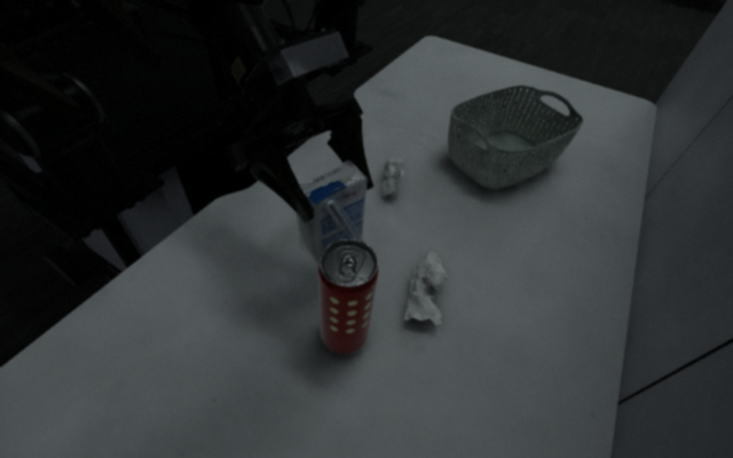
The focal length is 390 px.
Between the white crumpled tissue located at (418, 301) and the green basket located at (514, 149), the greater distance from the camera belongs to the green basket.
Between the spot at pixel (226, 376) and the spot at pixel (245, 112), the object deeper in the scene is the spot at pixel (245, 112).
The nearer to the camera, of the spot at pixel (252, 32) and the spot at pixel (20, 323), is the spot at pixel (252, 32).
Measured point to point, the white crumpled tissue located at (418, 301) and the green basket located at (514, 149) are 16.6 inches apart.
For the spot at pixel (565, 276) versus the spot at pixel (505, 439), the deeper object is the spot at pixel (565, 276).
The distance from the camera to the red drink can located at (337, 318) is 15.1 inches.
